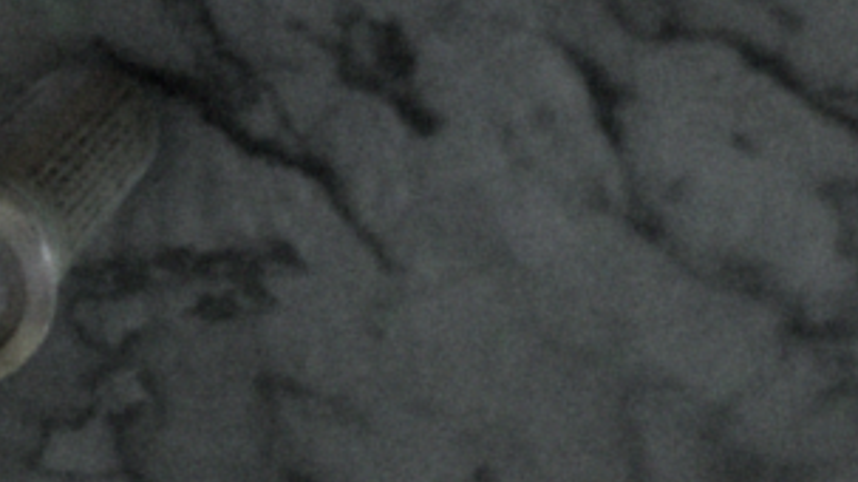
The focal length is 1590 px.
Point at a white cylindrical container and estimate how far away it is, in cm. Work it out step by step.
Pixel: (86, 131)
Endpoints: (5, 108), (121, 201)
Apparent span = √((121 - 5)² + (201 - 108)²) = 149 px
Actual span ≈ 2.8 cm
Distance = focal length · actual span / apparent span = 1590 · 2.8 / 149 = 29.9 cm
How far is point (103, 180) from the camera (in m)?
0.296
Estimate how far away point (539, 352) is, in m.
0.357
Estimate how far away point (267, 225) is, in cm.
34.6
